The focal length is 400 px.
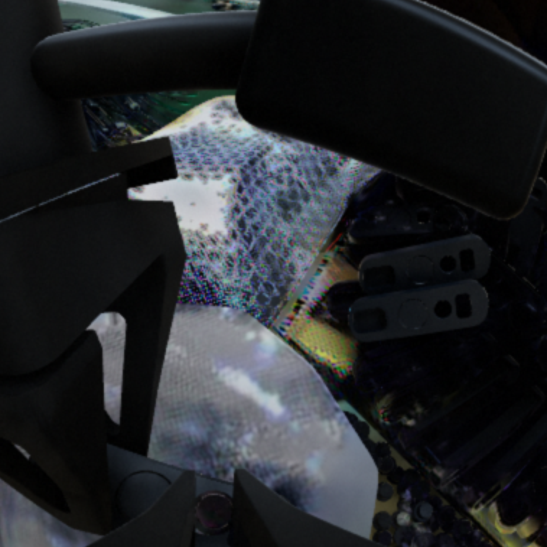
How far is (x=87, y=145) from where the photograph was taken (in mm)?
76

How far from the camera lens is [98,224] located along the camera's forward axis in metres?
0.072

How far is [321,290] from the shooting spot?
311mm

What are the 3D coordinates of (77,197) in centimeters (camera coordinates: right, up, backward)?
(-3.3, 1.3, -6.2)

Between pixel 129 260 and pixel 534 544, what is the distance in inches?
10.96

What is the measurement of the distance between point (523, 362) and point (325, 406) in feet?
0.476

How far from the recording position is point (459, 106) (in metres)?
0.042

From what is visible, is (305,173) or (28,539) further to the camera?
(305,173)

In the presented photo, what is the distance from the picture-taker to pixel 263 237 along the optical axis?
0.270 meters

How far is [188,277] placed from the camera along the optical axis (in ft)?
0.857

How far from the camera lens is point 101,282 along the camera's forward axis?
0.068m

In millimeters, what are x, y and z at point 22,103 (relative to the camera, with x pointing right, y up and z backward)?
(-43, 31, -56)

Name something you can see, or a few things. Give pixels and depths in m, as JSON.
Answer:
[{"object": "dark housing", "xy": [386, 315], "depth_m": 0.245}]

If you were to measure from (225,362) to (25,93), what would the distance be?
16.7cm

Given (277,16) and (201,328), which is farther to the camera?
(201,328)

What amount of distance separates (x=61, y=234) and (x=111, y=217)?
0.87 inches

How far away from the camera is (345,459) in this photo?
0.595 ft
